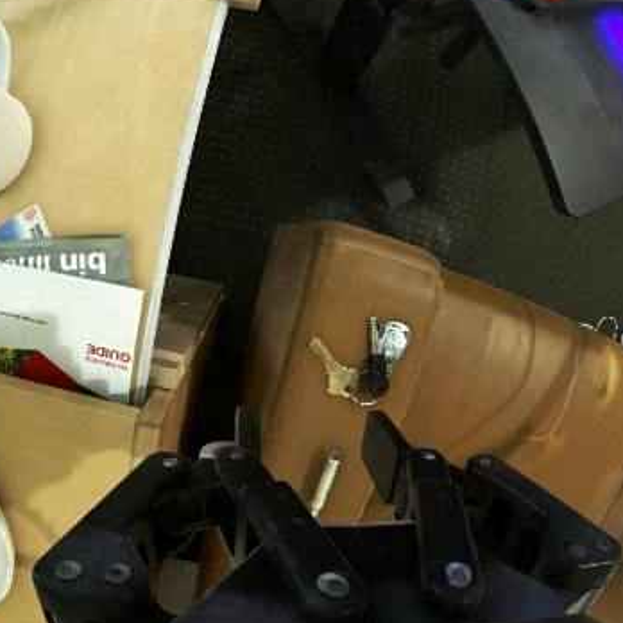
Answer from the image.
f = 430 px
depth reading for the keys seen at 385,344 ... 31.4 cm
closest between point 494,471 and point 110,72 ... point 494,471
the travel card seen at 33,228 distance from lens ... 26.6 cm
